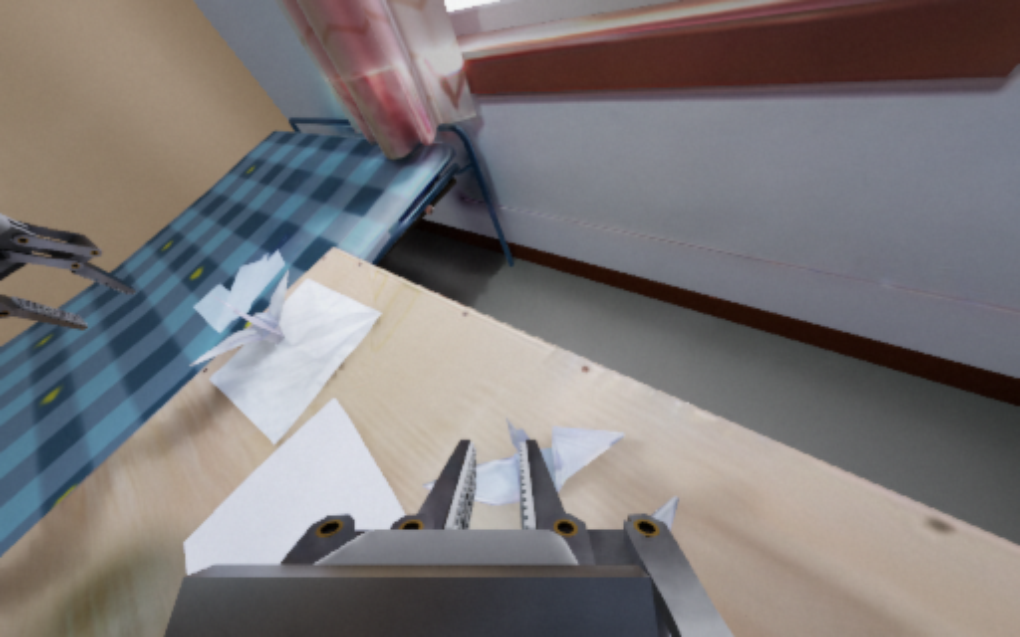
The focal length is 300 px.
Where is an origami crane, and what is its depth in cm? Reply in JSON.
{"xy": [574, 442], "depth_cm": 23.2}
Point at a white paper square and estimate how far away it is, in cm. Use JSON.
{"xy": [317, 317], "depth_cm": 48.9}
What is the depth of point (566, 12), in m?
0.684
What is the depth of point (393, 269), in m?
1.613
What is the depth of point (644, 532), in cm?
7.4
